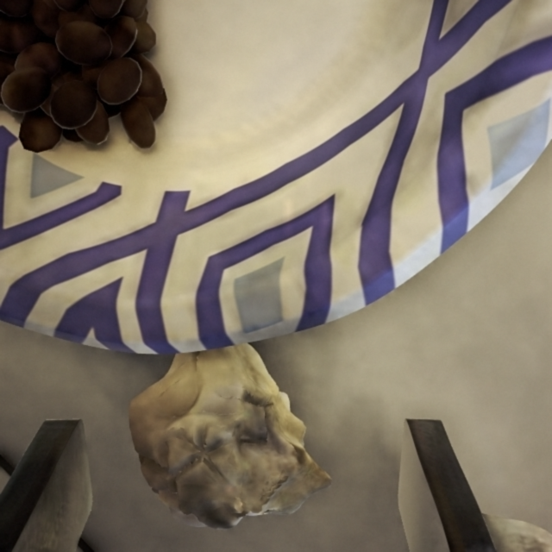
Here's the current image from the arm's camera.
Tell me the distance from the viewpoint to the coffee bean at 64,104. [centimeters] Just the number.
12.7

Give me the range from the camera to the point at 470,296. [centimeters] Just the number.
14.6

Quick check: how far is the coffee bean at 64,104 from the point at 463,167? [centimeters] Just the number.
7.7

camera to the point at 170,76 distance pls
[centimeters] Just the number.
13.5

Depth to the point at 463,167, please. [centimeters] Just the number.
9.8

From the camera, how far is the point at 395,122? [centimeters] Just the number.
11.1

